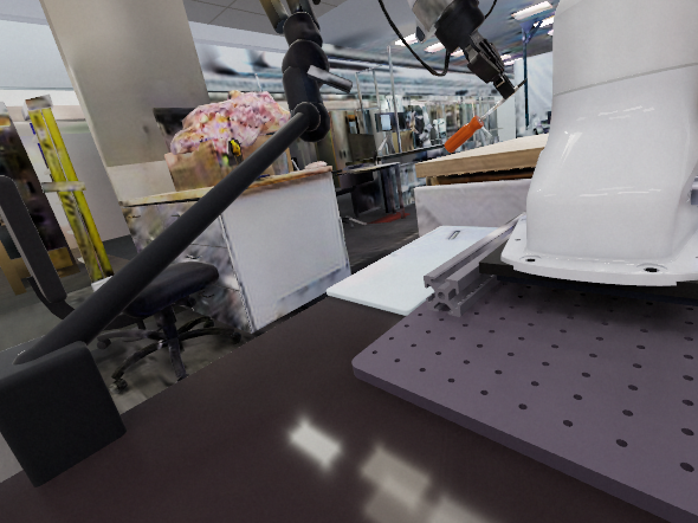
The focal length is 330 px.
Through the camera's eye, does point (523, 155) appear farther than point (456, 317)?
Yes

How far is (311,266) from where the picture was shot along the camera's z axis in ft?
6.898

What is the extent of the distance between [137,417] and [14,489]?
0.080 m

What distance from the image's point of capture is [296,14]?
1.969ft

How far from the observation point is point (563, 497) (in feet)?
0.553

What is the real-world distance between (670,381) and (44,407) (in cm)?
42.6

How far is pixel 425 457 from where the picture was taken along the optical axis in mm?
206

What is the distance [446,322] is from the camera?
326mm

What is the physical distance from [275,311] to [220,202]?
1.606 m

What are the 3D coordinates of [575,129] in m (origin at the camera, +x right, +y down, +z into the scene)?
(0.204, -0.118, 0.290)

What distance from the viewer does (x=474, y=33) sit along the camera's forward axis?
0.580 meters

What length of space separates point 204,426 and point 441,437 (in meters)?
0.187

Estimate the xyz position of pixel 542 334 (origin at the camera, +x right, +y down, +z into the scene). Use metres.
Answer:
(0.166, 0.063, 0.278)

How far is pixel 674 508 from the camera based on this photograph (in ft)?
0.475

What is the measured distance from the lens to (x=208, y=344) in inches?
77.30

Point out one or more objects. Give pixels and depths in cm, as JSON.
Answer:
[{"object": "orange screwdriver", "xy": [448, 146], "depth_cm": 70.5}]

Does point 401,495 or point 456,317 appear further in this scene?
point 456,317

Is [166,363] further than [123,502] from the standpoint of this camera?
Yes
